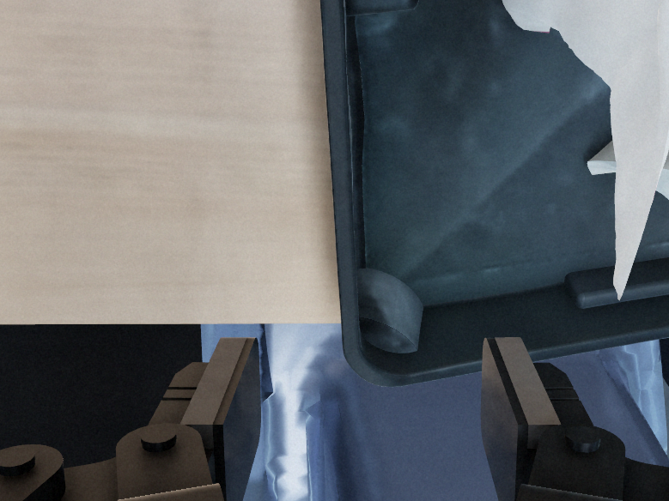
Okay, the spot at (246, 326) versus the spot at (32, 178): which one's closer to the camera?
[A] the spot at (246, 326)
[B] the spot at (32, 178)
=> [B]
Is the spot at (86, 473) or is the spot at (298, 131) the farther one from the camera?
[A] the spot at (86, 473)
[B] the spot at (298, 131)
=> [B]
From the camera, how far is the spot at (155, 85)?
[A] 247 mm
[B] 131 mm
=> [A]
